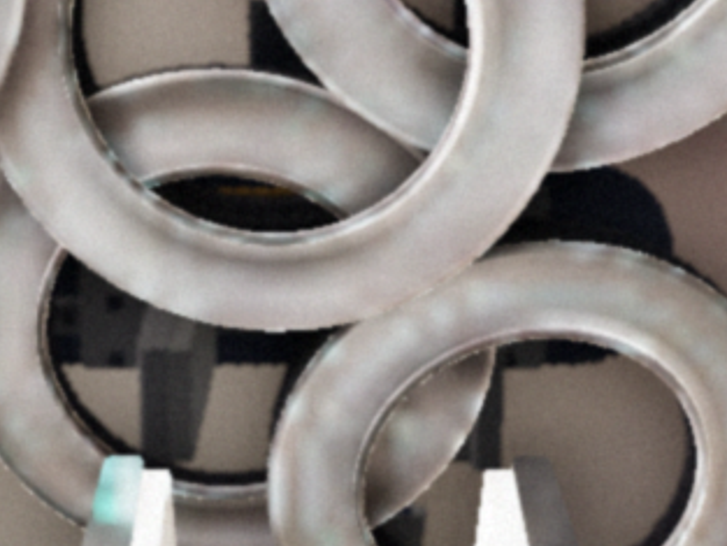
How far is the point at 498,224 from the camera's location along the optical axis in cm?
13.4

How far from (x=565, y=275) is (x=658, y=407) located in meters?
0.03

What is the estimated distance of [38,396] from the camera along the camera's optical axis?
0.15 metres

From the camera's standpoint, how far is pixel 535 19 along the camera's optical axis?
0.412 ft

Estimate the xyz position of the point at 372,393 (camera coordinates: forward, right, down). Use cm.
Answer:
(14.5, 0.1, 1.5)

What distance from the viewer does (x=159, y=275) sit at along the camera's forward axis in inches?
5.37

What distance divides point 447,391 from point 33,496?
0.181 ft

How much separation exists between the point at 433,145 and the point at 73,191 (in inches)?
1.60

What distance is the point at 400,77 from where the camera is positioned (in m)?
0.13

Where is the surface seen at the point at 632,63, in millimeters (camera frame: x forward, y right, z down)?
(131, 29, -23)

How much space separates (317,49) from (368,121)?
10 mm

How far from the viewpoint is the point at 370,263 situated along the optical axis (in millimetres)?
136

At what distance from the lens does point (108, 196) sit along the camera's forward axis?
5.24 inches

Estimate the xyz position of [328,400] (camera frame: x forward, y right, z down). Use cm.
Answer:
(14.5, -0.4, 1.5)

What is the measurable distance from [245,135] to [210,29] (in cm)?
1.2

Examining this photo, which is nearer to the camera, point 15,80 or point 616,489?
point 15,80

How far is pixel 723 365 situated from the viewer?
0.15 meters

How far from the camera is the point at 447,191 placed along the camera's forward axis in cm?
13.3

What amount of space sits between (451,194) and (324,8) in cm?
2.5
